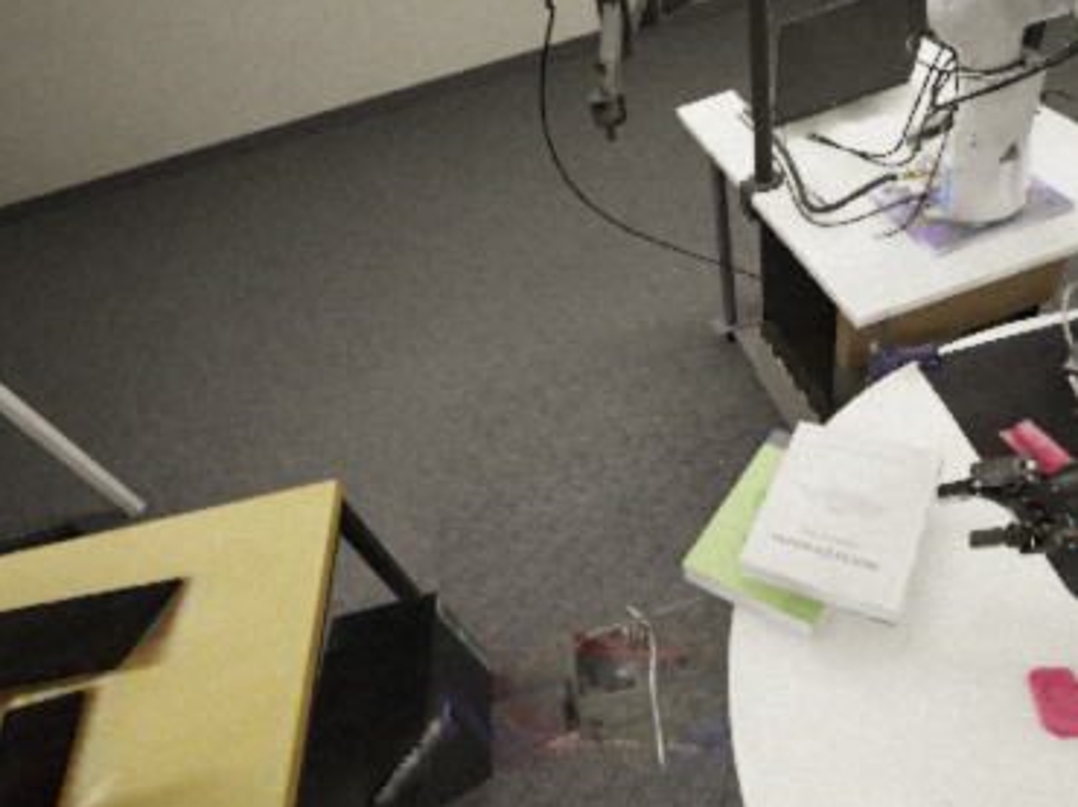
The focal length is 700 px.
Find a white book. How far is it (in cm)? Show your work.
Location: (849, 540)
Endpoints: (769, 490), (920, 540)
Apparent size = sqrt((920 - 769)^2 + (540 - 490)^2) = 159 px
Real size ≈ 18.2 cm
Distance = focal length * real size / apparent size = 700 * 18.2 / 159 = 80.1 cm
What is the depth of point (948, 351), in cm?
108.1
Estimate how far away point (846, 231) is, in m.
1.278
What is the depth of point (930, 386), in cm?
104.4
